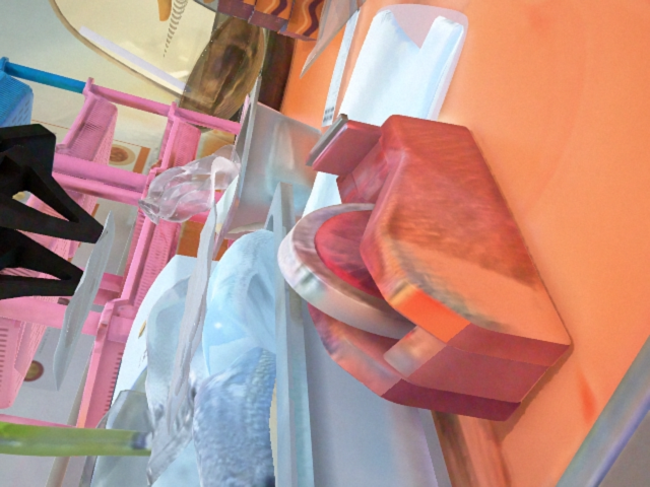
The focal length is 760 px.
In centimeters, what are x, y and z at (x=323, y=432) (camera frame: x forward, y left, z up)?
(31.5, 0.1, -7.9)

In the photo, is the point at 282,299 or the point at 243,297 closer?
the point at 282,299

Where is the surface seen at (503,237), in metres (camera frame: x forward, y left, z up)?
(0.325, -0.077, 0.002)

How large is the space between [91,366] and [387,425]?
51.6 centimetres

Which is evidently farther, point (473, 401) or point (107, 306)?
point (107, 306)

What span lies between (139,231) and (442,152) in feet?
2.359

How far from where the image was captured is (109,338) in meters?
0.763

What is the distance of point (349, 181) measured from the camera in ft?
1.363

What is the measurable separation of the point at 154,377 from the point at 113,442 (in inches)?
2.11

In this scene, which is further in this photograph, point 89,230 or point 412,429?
point 89,230

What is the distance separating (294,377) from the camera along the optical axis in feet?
1.030

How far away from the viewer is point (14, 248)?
46.2 cm

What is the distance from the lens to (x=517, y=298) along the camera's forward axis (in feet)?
0.942

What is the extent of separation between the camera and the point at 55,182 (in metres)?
0.444

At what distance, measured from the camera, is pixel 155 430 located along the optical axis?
47.3cm

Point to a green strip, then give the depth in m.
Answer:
(16, 436), 0.441 m

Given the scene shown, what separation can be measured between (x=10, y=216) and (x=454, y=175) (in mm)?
236

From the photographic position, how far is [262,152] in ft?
2.693

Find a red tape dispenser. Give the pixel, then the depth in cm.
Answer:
(419, 197), 33.4 cm
